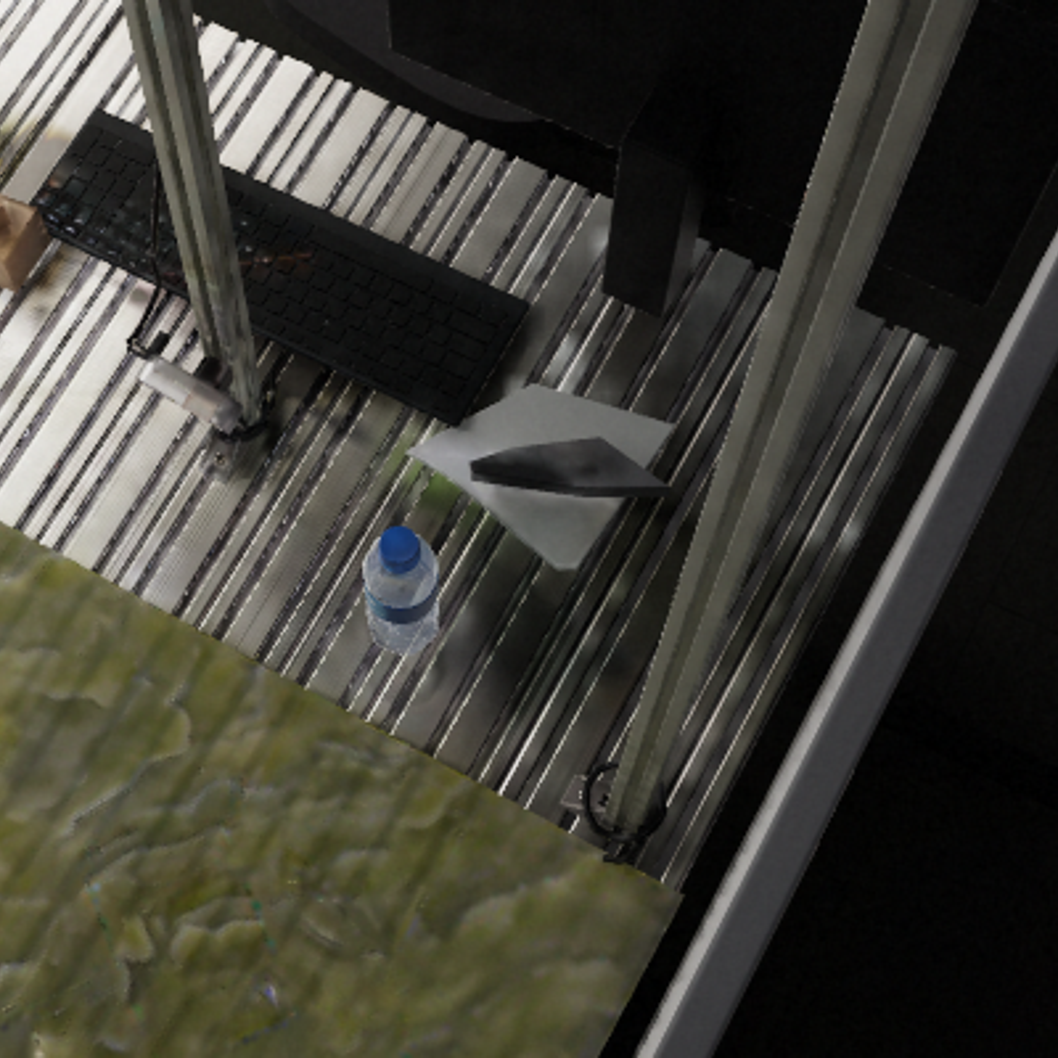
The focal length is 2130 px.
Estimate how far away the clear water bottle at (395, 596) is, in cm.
164.3
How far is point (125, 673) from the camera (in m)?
1.773
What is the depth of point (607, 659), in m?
1.744
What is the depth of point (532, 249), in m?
1.897
